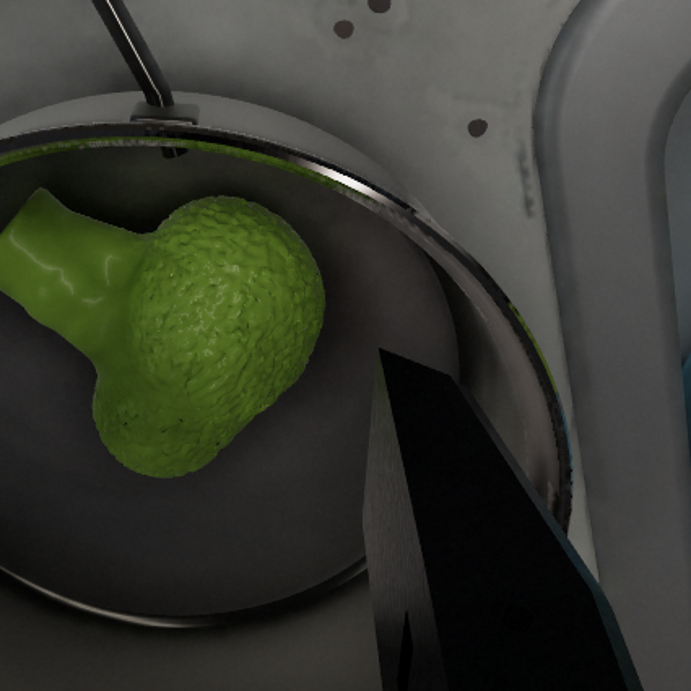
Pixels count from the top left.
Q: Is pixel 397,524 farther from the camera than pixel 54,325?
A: no
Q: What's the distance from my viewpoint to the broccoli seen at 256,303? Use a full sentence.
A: Relative to the camera, the broccoli seen at 256,303 sits at a depth of 11.8 centimetres.
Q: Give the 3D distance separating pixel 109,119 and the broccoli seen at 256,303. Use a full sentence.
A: The 3D distance between pixel 109,119 and the broccoli seen at 256,303 comes to 2.7 centimetres.
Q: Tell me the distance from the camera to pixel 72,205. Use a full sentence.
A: The depth at pixel 72,205 is 13.1 centimetres.
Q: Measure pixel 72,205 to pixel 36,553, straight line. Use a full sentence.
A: As the crow flies, pixel 72,205 to pixel 36,553 is 5.9 centimetres.
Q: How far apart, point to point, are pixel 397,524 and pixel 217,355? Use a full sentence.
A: The direct distance between pixel 397,524 and pixel 217,355 works out to 3.5 centimetres.
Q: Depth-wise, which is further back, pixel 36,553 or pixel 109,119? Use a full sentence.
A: For pixel 36,553 versus pixel 109,119, the deeper object is pixel 36,553.
